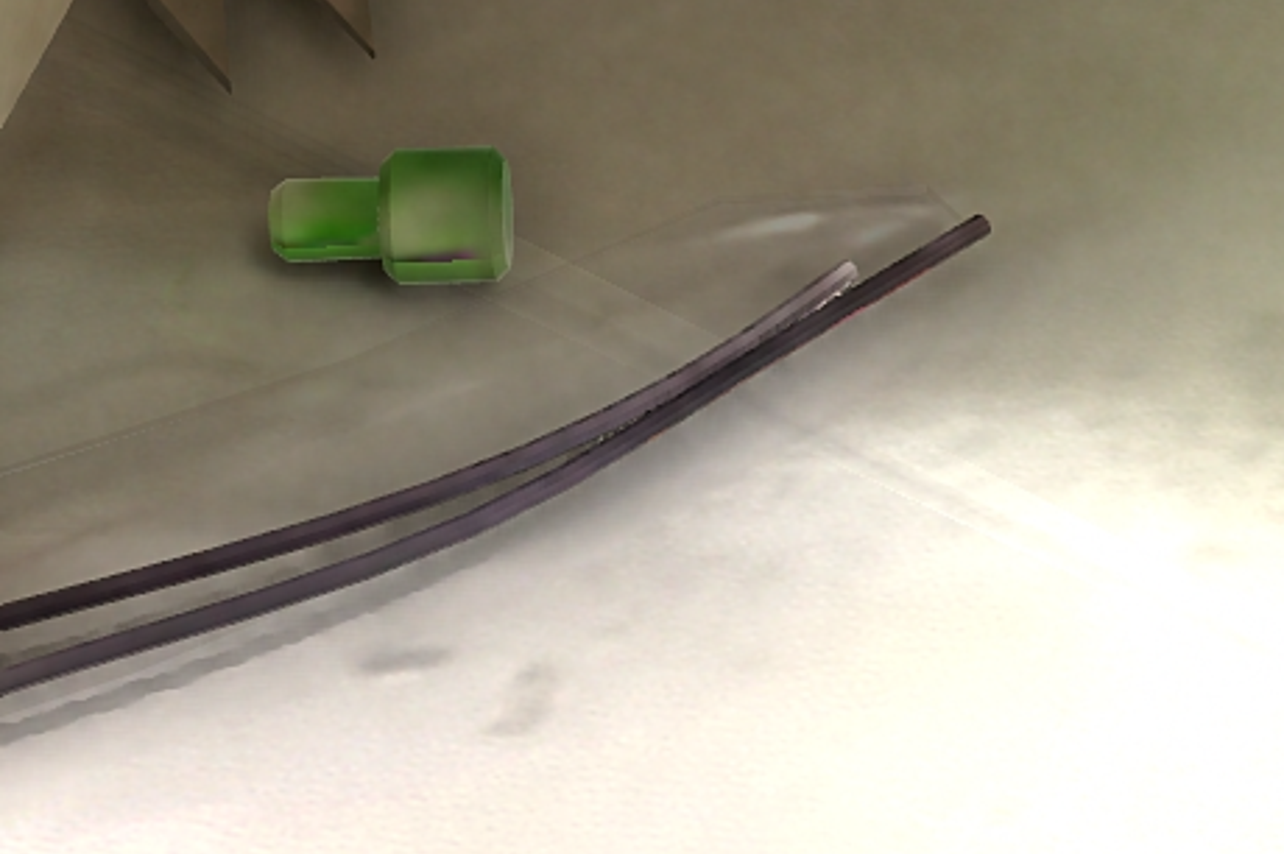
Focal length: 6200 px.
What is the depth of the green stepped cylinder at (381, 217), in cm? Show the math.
Real size ~ 2.4 cm
Endpoints: (268, 222), (513, 212)
Size in the image = sqrt((513 - 268)**2 + (222 - 212)**2) = 245 px
Distance = focal length * real size / size in the image = 6200 * 2.4 / 245 = 60.7 cm
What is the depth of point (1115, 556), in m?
0.595
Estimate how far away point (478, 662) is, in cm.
58.4
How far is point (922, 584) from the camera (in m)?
0.592
